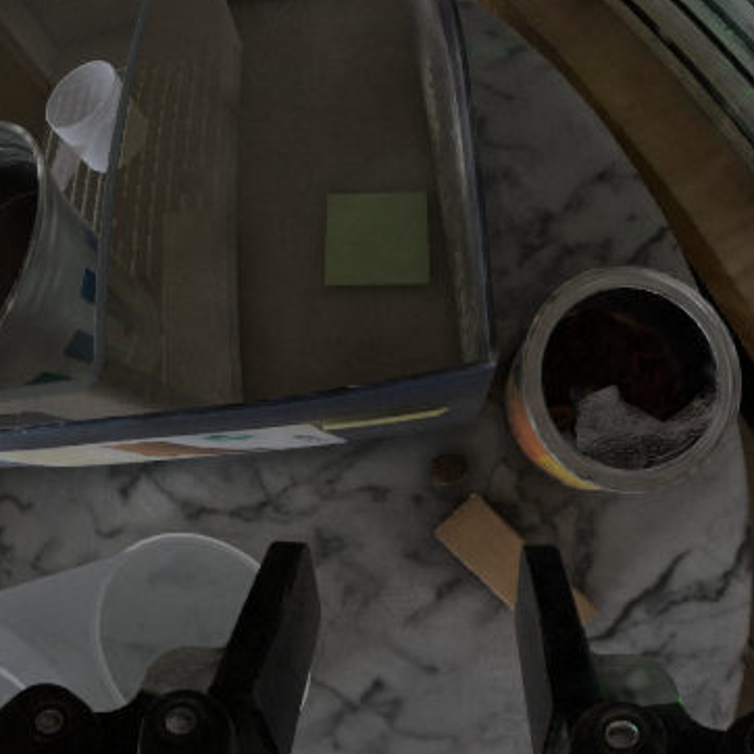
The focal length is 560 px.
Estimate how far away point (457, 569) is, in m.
0.231
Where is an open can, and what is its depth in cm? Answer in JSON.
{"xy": [644, 411], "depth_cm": 23.3}
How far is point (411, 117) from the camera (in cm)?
29.6
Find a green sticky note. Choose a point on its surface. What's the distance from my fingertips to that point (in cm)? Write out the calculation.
Where the fingertips would meet: pixel (413, 577), depth ~ 10.0 cm
Green sticky note: pixel (363, 238), depth ~ 27.2 cm
Forward = object depth - fingertip depth = 27.2 - 10.0 = 17.2 cm
Right of the fingertips ~ -3.3 cm
Down from the fingertips ~ -8.9 cm
Straight-line distance = sqrt(forward**2 + right**2 + down**2) = sqrt(17.2**2 + (-3.3)**2 + (-8.9)**2) = 19.6 cm
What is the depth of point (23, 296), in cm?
13.7
